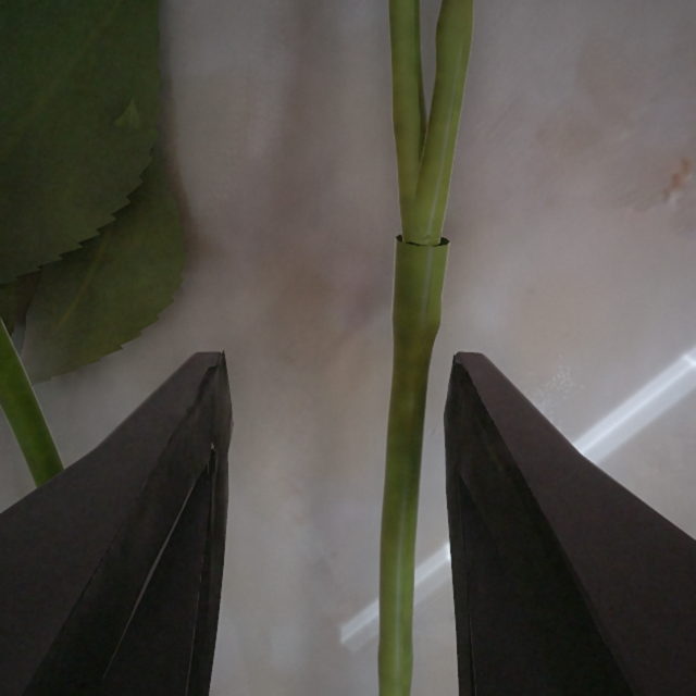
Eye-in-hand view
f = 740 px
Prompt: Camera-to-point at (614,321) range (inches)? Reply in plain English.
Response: I'd say 5.3 in.

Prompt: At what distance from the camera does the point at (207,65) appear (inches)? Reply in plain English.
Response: Approximately 4.7 in.

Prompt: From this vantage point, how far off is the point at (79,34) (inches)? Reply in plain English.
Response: Depth: 4.2 in.

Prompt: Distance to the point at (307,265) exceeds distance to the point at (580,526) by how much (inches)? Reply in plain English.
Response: The point at (307,265) is farther by 2.7 in.

